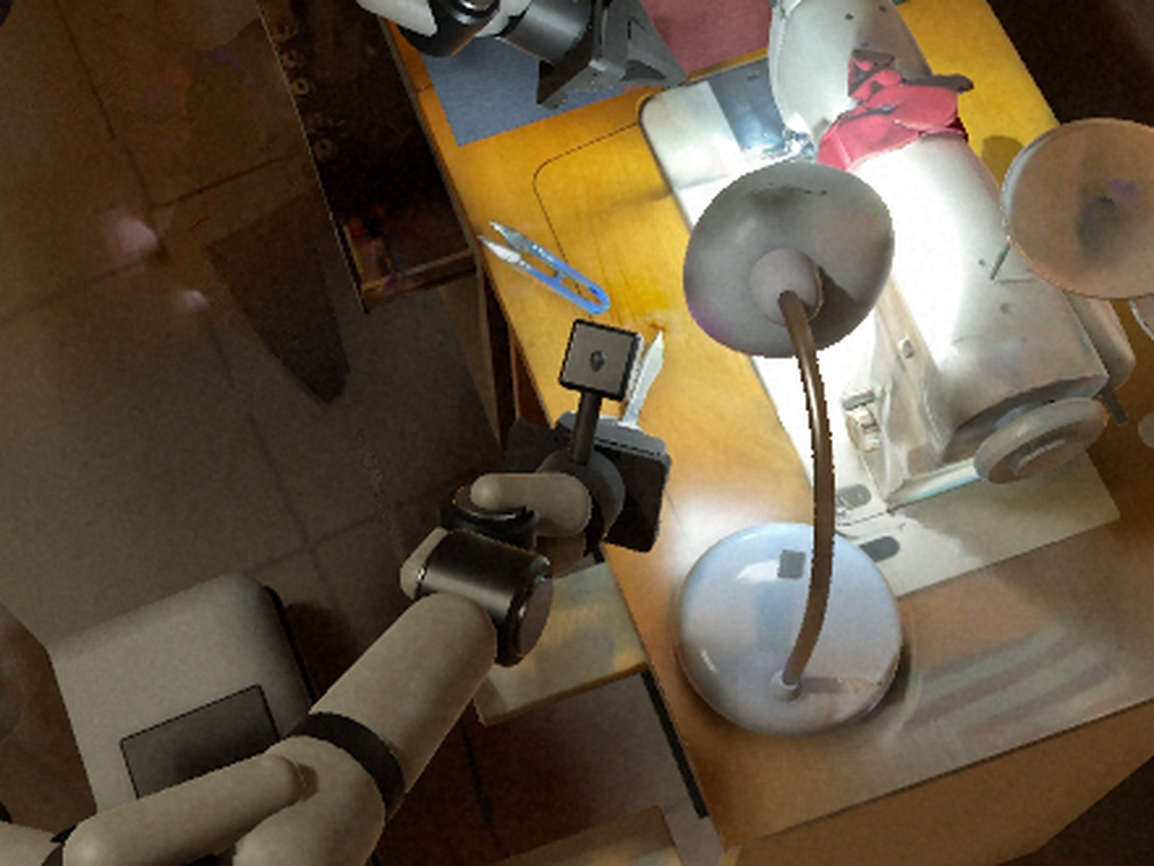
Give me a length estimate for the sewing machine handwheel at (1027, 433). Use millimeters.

75 mm

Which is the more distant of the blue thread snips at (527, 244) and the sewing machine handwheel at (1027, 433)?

The blue thread snips

